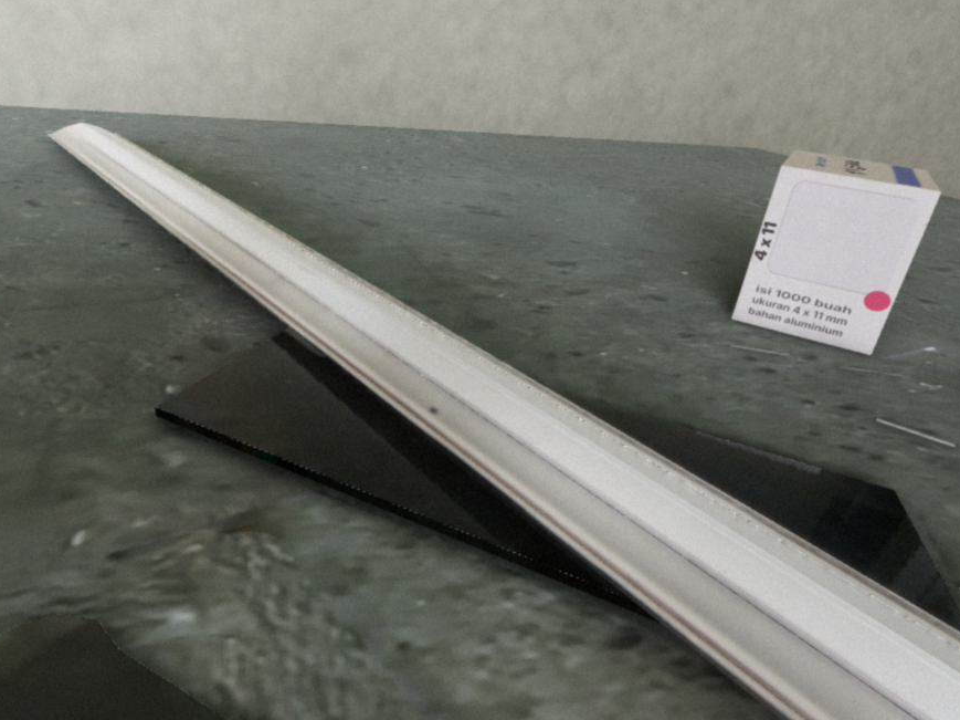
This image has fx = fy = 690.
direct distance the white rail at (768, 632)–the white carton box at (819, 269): 34 centimeters
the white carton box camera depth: 46 centimeters
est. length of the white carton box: 14 centimeters
